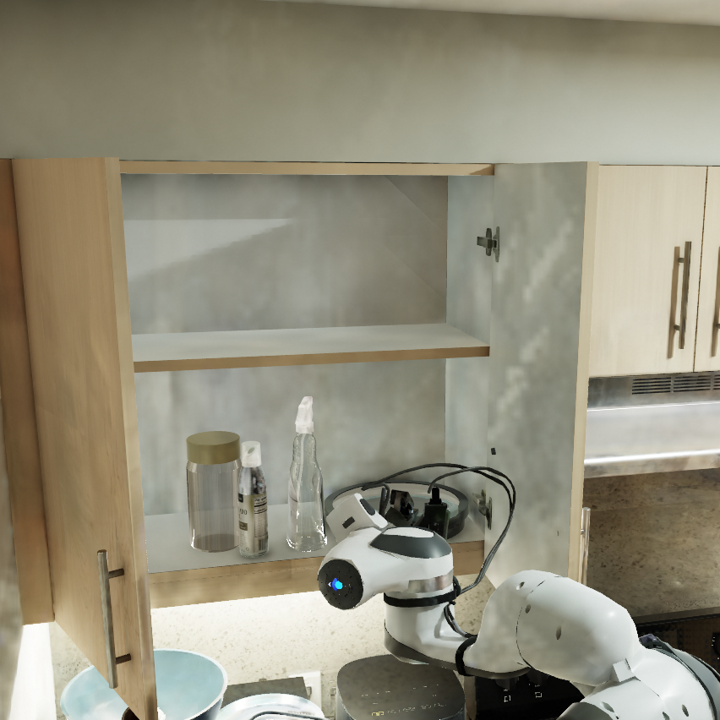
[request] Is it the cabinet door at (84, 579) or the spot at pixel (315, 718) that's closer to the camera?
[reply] The cabinet door at (84, 579).
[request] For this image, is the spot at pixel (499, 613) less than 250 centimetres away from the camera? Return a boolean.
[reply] True
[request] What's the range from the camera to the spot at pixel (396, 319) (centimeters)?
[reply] About 201 centimetres.
